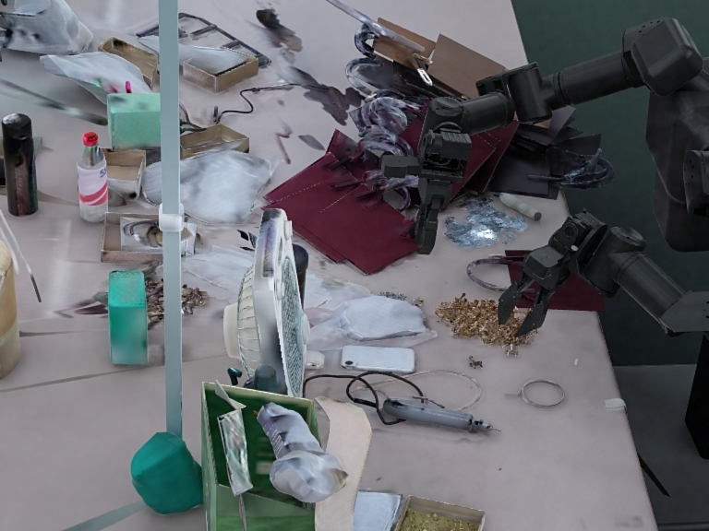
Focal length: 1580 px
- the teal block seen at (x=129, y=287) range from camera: 3.10 meters
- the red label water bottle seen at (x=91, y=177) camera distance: 3.48 meters
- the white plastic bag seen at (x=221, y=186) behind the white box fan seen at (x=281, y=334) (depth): 0.82 meters
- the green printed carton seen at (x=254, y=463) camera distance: 2.79 meters
